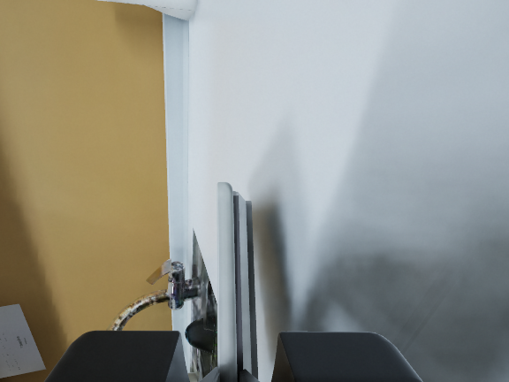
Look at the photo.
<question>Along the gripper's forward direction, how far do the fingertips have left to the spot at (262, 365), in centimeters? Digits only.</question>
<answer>8.5</answer>
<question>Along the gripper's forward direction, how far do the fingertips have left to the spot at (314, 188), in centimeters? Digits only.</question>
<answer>3.9</answer>
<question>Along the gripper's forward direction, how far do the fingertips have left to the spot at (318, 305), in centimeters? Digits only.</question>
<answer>2.4</answer>
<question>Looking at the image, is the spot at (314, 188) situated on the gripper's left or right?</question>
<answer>right</answer>
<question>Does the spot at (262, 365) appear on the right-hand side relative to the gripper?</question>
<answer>yep</answer>
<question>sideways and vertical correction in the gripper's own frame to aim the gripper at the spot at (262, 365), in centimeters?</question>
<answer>3.5 right, 9.2 down</answer>
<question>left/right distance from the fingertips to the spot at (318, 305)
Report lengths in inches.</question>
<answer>2.1 right</answer>
